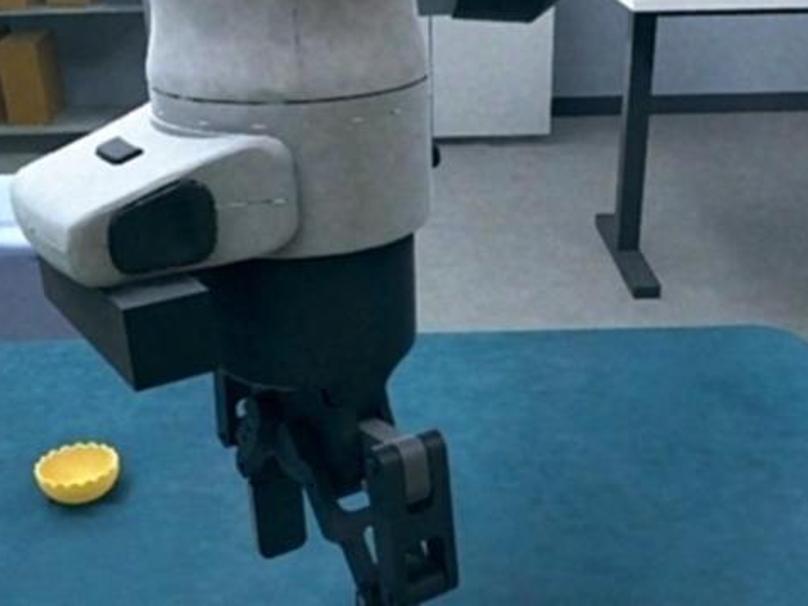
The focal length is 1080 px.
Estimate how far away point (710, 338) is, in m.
0.826
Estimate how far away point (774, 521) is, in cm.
60.9
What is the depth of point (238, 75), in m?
0.300
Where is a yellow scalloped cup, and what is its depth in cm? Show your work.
Position in the image: (82, 462)
Edges: (36, 472), (117, 472)
Apparent span = 117 - 36 = 81 px
Actual span ≈ 4.8 cm
Distance from the camera = focal length × actual span / apparent span = 1080 × 4.8 / 81 = 64.0 cm
